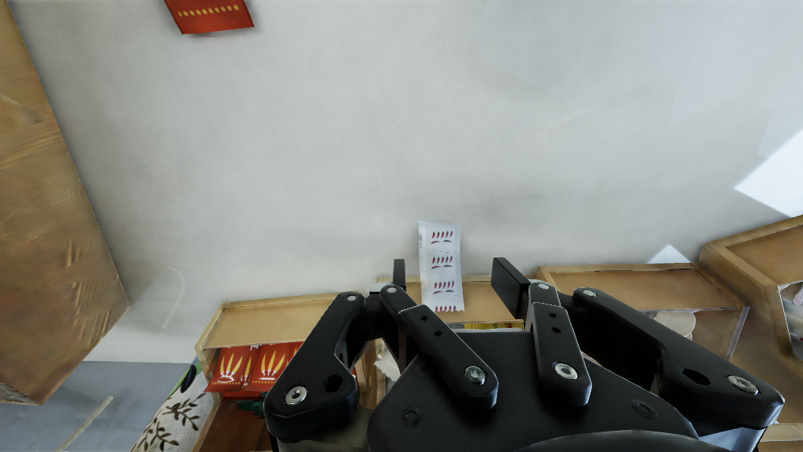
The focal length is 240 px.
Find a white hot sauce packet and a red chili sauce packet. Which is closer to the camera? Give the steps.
White hot sauce packet: at (439, 286), depth ≈ 21.8 cm
Red chili sauce packet: at (230, 355), depth ≈ 25.8 cm
Compare the depths: 21.8 < 25.8
Answer: white hot sauce packet
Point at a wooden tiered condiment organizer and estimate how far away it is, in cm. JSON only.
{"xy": [267, 323], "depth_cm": 25.5}
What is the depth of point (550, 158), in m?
0.17
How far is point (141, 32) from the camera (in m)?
0.12
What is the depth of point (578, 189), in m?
0.19
